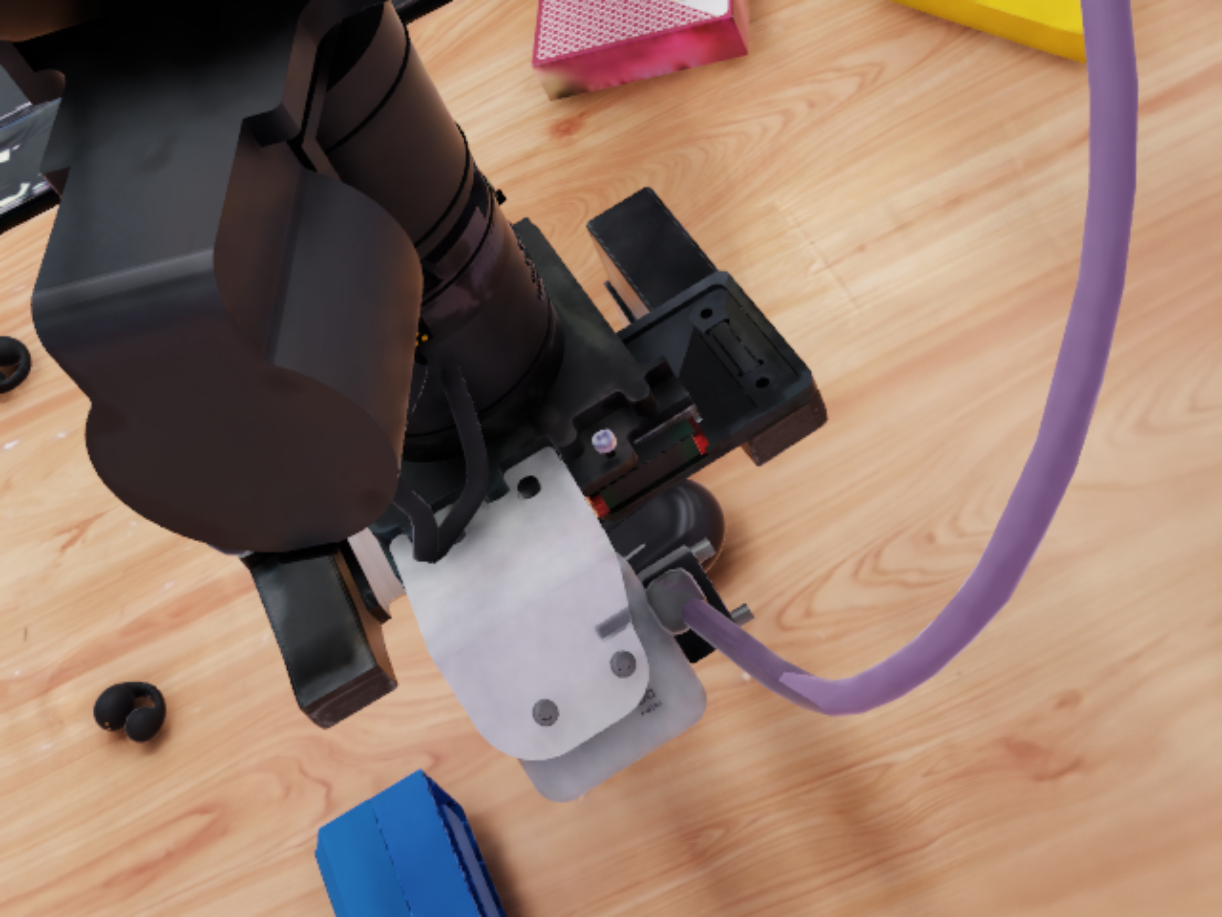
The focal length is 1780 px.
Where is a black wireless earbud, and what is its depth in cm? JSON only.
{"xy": [117, 711], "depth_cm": 65.1}
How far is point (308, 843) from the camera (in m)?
0.605
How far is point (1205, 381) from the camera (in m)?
0.577
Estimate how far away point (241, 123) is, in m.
0.311
